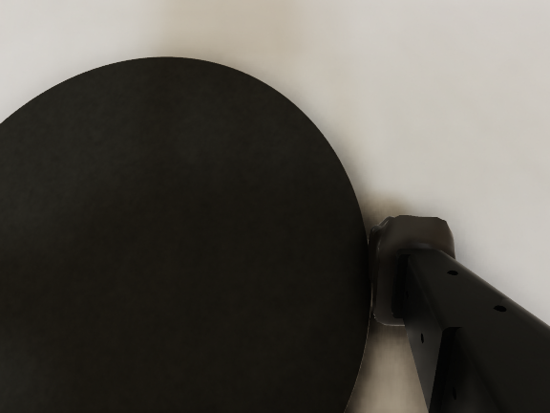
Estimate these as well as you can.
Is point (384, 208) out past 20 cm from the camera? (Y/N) N.
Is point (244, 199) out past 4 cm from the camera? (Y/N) Y.
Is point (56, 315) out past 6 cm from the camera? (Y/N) Y.
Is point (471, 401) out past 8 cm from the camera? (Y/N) N.
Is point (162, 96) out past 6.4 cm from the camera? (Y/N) Y.
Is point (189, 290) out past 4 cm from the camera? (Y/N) Y.
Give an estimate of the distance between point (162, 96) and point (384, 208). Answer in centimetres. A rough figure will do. 6 cm.
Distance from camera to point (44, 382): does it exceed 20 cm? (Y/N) N.
